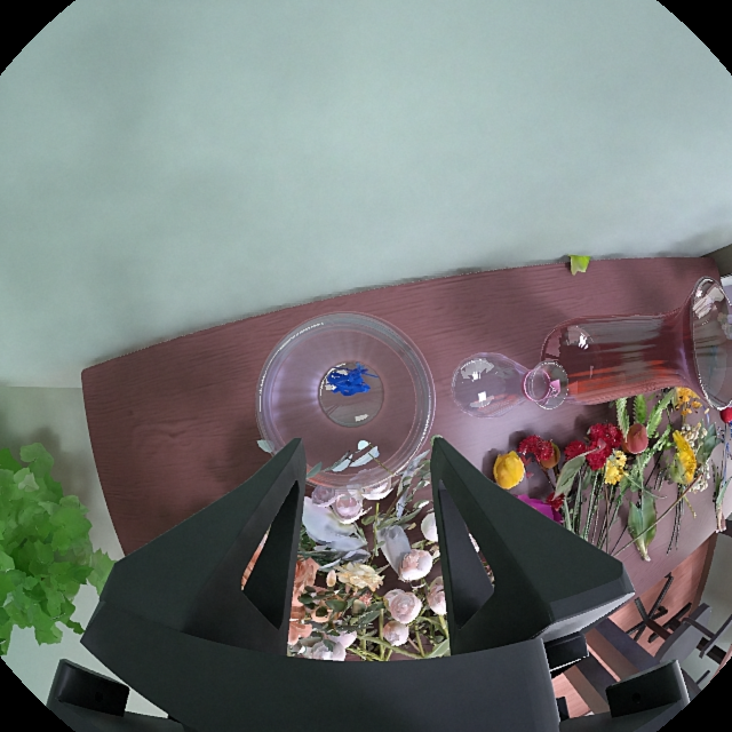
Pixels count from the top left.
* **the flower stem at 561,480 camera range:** 30.0 cm.
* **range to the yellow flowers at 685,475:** 29.4 cm.
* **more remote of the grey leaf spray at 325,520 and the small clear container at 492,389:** The small clear container.
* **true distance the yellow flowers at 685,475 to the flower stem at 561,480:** 26.7 cm.
